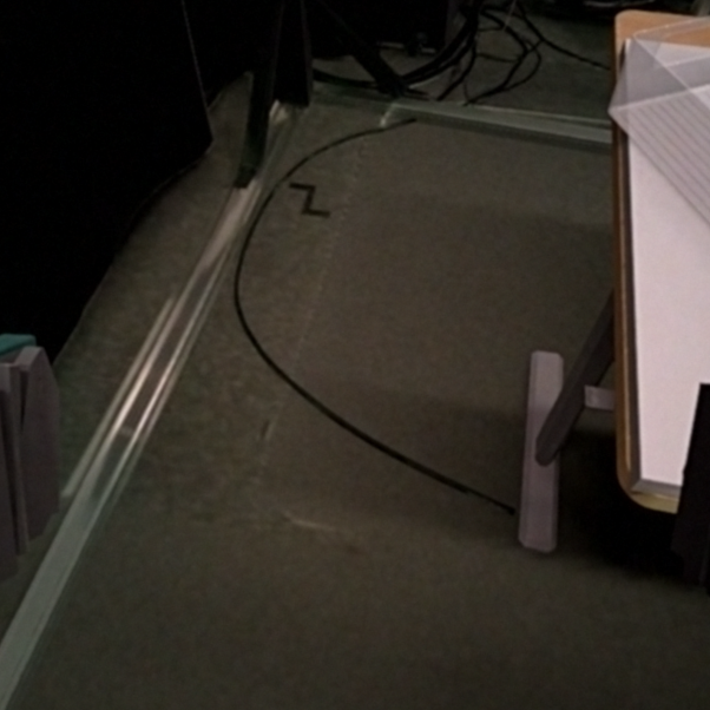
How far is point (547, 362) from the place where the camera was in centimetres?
120.3

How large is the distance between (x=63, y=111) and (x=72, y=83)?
0.066 m

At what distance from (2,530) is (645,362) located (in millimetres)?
431

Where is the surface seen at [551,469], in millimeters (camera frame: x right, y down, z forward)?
(337, 197, 1082)

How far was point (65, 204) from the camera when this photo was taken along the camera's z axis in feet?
3.873

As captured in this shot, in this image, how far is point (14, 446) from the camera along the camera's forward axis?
71 millimetres

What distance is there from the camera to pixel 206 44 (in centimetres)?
157.6

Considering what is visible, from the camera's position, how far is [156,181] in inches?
58.87

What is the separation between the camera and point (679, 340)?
1.442 ft

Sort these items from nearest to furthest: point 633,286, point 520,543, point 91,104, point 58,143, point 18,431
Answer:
point 18,431, point 633,286, point 520,543, point 58,143, point 91,104

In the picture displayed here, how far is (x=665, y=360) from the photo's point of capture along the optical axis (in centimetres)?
43.0

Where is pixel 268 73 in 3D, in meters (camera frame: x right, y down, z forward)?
(-0.195, -0.634, 1.424)

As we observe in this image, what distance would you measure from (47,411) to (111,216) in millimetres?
1404

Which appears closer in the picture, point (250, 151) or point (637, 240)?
point (637, 240)

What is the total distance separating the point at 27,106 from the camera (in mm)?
1037

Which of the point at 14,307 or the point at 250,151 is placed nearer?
the point at 14,307

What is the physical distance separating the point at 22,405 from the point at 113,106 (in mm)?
1400

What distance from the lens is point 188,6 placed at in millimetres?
1463

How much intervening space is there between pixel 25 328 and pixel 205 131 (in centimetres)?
68.2

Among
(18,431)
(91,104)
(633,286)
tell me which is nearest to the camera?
(18,431)

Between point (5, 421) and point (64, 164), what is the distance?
125.1cm

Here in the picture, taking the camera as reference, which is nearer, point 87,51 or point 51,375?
point 51,375

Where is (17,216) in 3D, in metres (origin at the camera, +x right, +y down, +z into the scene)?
(-0.562, -0.231, 1.058)
